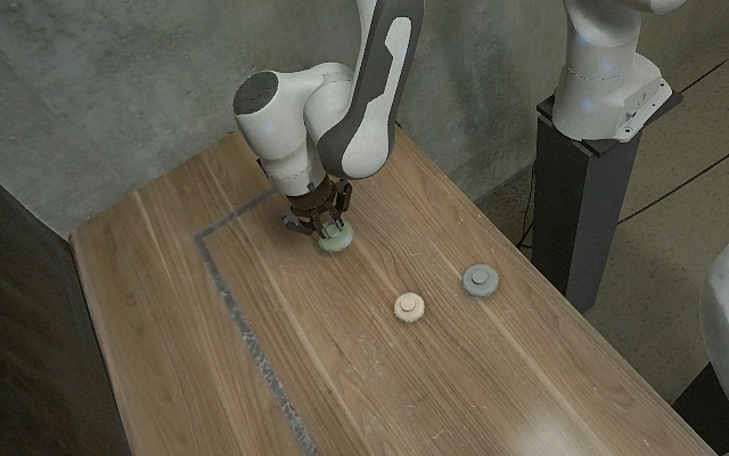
[request] Distance between the spot at (x=725, y=178) and the spot at (x=153, y=220) please
In centimeters, please.
[reply] 184.2
[request] Camera-wise, the spot at (x=647, y=163) or the spot at (x=153, y=220), which is closer?
[reply] spot at (x=153, y=220)
[request] distance from camera to the spot at (x=76, y=184), in centimeters?
[reply] 117.9
[request] Between the spot at (x=725, y=178) and the spot at (x=613, y=30), which is at greater depth?
[reply] spot at (x=725, y=178)
[request] Distance of the spot at (x=550, y=138) from the lens, in centimeters?
[reply] 110.1
[request] What is the depth value of the spot at (x=564, y=432), in centimeters?
[reply] 77.7
[request] Estimate the distance that separates the spot at (x=613, y=30) and the spot at (x=564, y=432). In centimeters, please.
[reply] 61.4
[request] How far apart are the spot at (x=647, y=163) and the spot at (x=76, y=184) in real space, point to point, in centimeters?
[reply] 183.7
